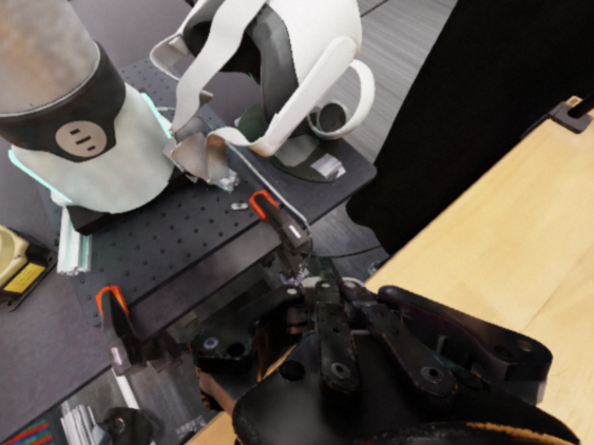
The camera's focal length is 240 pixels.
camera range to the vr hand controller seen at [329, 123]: 34.4 cm
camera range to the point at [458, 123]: 66.9 cm
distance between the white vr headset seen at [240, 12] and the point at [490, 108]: 63.5 cm
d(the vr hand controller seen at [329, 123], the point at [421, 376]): 32.8 cm
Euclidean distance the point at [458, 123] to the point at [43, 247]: 89.1 cm
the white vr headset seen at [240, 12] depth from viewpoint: 20.5 cm
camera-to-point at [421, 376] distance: 7.3 cm
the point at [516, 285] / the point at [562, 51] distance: 46.1 cm
